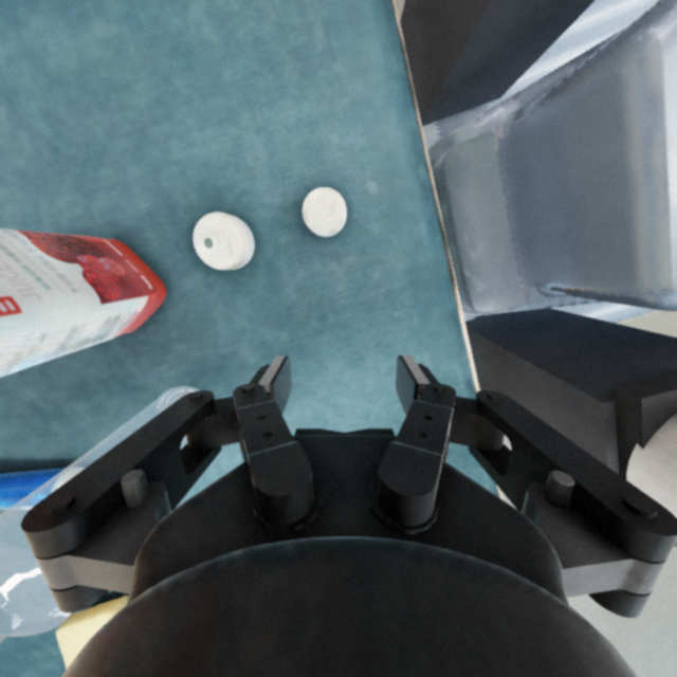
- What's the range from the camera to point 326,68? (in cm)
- 18.9 centimetres
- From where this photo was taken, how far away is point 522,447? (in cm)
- 8.4 centimetres
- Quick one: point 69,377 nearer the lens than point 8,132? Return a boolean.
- false
